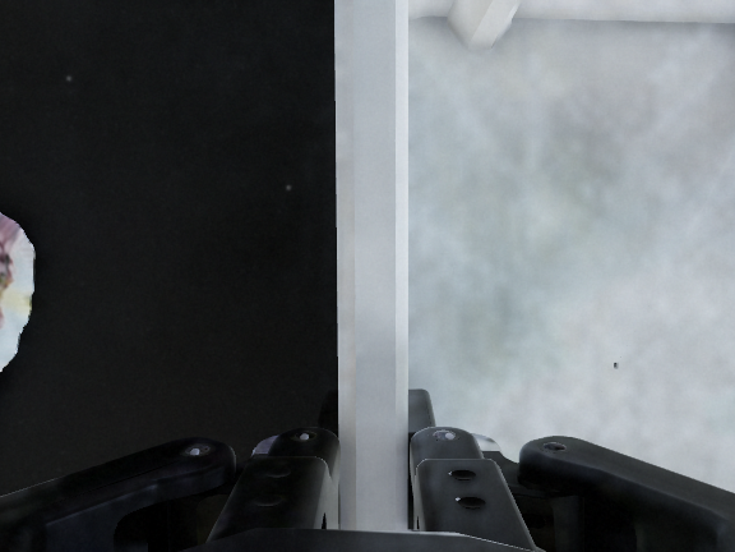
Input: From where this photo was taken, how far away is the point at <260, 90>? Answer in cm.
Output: Roughly 23.5 cm
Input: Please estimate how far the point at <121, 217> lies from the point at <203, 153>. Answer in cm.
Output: Roughly 3.5 cm
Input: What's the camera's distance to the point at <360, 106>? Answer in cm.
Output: Roughly 11.8 cm
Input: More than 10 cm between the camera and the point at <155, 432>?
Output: Yes
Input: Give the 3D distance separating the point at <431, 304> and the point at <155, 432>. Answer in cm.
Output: Roughly 10.5 cm
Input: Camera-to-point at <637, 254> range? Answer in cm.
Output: Roughly 24.0 cm
